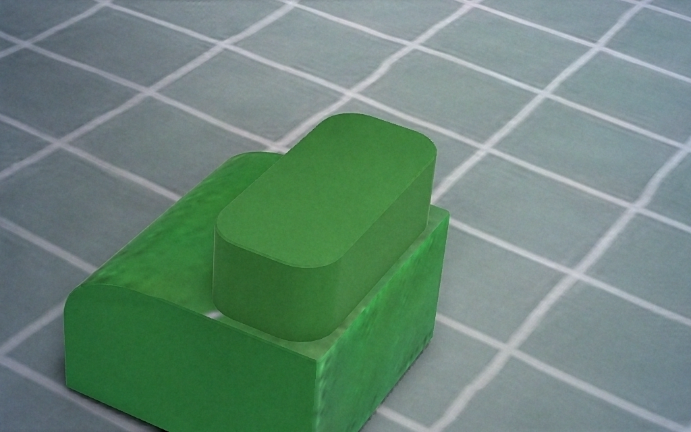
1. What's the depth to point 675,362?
36.7 cm
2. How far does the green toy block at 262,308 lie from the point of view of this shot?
29.9 cm
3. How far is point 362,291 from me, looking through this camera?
31.2 cm
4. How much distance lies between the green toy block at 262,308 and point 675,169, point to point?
18.3 cm
